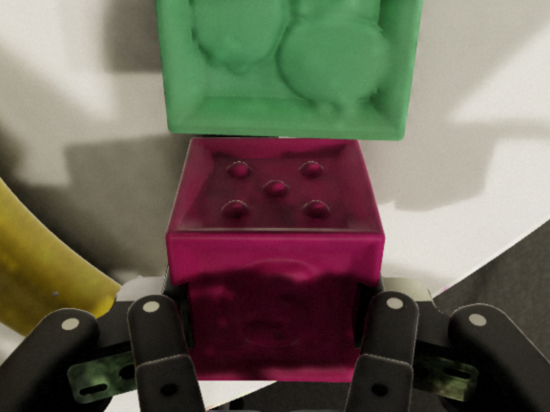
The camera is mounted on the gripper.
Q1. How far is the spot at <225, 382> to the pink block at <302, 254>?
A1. 13.3 centimetres

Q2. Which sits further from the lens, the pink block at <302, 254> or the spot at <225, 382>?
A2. the spot at <225, 382>

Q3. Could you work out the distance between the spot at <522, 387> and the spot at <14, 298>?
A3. 15.1 centimetres

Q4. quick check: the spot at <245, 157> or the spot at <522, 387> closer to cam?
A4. the spot at <522, 387>

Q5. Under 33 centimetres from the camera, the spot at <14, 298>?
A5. yep

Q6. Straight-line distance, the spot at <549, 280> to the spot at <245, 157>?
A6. 119.6 centimetres

